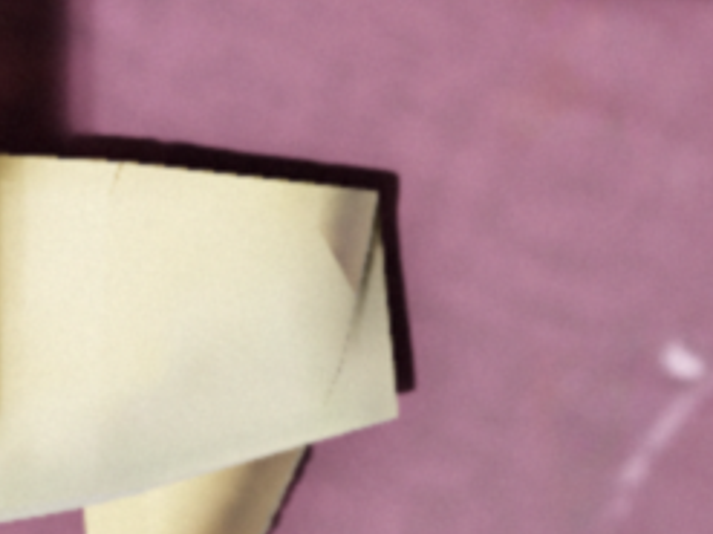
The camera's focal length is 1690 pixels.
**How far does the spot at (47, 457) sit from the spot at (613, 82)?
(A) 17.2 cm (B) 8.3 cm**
B

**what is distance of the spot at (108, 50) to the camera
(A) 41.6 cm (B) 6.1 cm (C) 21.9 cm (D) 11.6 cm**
C

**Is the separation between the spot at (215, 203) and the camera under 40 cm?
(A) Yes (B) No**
A

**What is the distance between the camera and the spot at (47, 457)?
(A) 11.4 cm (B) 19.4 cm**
B

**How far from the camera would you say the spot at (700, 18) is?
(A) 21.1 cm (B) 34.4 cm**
A

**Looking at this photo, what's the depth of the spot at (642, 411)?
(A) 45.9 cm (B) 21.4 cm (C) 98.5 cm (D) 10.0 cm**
B

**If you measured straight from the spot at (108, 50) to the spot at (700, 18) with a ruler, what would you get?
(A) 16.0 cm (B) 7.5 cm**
B

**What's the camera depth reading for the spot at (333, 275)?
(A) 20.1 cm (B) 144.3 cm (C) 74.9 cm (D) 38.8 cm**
A

